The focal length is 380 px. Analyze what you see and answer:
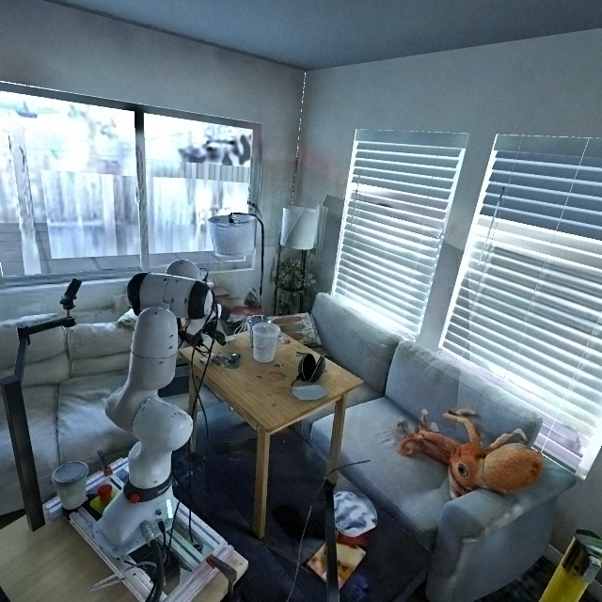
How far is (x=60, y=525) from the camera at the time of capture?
3.674ft

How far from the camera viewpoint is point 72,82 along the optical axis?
2.22m

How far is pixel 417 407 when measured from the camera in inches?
84.47

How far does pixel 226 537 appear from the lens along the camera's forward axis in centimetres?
143.7

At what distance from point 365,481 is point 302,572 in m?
0.51

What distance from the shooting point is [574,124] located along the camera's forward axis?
1.63m

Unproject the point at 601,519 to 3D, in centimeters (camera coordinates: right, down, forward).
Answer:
(135.7, 98.8, 173.2)

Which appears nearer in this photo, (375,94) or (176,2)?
(176,2)

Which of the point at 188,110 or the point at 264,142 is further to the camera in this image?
the point at 264,142

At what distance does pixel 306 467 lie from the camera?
1.80 metres

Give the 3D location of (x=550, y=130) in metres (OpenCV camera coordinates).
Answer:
(1.111, -0.759, 1.706)

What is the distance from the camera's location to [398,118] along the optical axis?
7.741ft

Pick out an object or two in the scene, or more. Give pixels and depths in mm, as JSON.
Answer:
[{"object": "plush octopus", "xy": [467, 462], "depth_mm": 1662}, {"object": "arc lamp", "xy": [237, 235], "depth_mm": 2776}, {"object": "shelf lamp", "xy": [295, 226], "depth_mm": 2838}, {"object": "tub", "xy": [71, 479], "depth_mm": 1089}]

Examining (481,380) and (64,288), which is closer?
(481,380)

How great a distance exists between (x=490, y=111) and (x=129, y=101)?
2.11m

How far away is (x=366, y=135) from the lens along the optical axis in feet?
8.49

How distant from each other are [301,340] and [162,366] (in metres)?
1.83

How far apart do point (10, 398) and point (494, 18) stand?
6.976 ft
